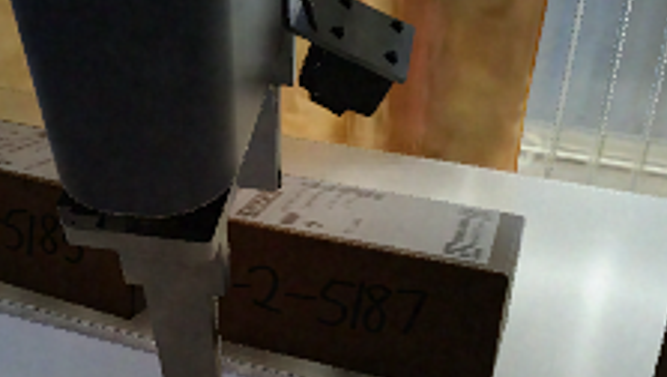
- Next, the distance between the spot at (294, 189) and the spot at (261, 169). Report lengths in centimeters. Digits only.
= 8.2
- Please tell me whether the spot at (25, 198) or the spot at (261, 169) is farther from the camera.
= spot at (25, 198)
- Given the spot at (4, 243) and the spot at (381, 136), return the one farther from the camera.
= spot at (381, 136)
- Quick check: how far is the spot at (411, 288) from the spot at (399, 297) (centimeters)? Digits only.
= 0.6
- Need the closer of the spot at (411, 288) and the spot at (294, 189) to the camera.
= spot at (411, 288)
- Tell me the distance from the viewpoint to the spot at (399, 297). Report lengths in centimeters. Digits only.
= 37.6
